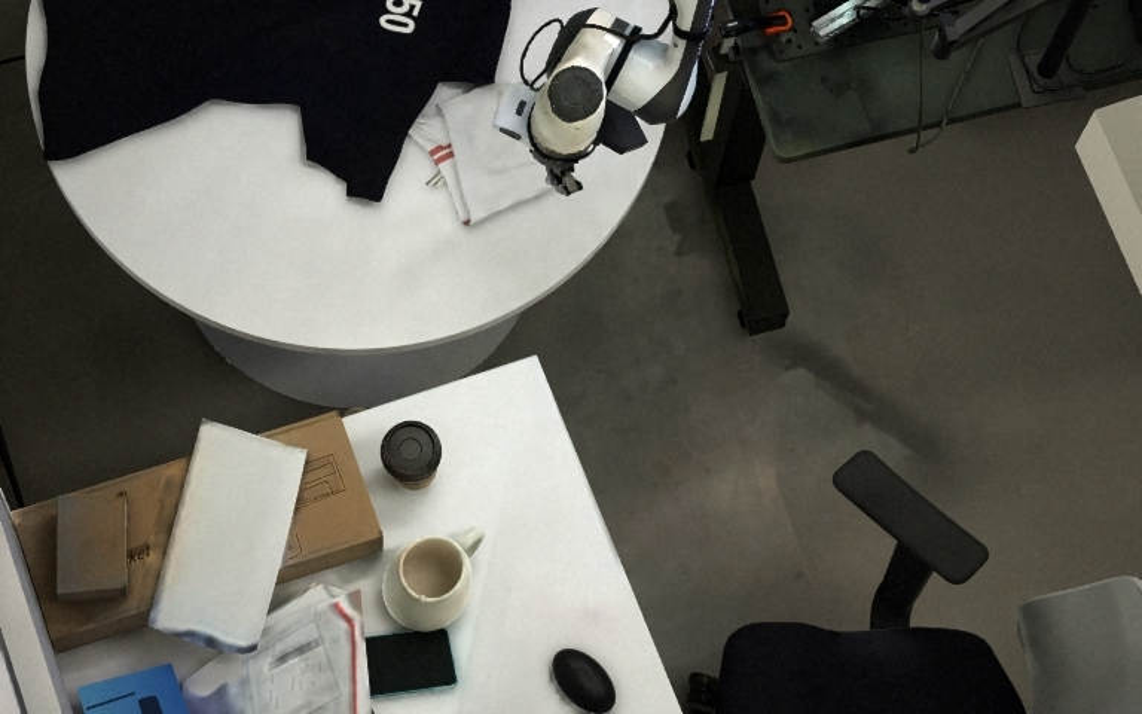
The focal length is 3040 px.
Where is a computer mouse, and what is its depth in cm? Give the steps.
Position in the image: (595, 696)
Edge pixels: (556, 653), (612, 709)
Span in the image = √((612 - 556)² + (709 - 653)²) = 79 px
Real span ≈ 10.4 cm
Depth = focal length · real span / span in the image = 3040 · 10.4 / 79 = 400.2 cm
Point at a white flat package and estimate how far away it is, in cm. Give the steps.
Position in the image: (244, 478)
Edge pixels: (200, 645), (255, 436)
Span in the image = √((255 - 200)² + (645 - 436)²) = 216 px
Real span ≈ 28.7 cm
Depth = focal length · real span / span in the image = 3040 · 28.7 / 216 = 403.9 cm
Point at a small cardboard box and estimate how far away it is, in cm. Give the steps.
Position in the image: (84, 527)
Edge pixels: (92, 493), (92, 599)
Span in the image = 599 - 493 = 106 px
Real span ≈ 13.6 cm
Depth = focal length · real span / span in the image = 3040 · 13.6 / 106 = 390.0 cm
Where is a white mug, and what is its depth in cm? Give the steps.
Position in the image: (431, 570)
Edge pixels: (415, 630), (439, 535)
Span in the image = √((439 - 415)² + (630 - 535)²) = 98 px
Real span ≈ 13.5 cm
Depth = focal length · real span / span in the image = 3040 · 13.5 / 98 = 418.8 cm
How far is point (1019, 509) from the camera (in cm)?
490.5
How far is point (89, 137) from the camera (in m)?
4.206
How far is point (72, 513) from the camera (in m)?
3.909
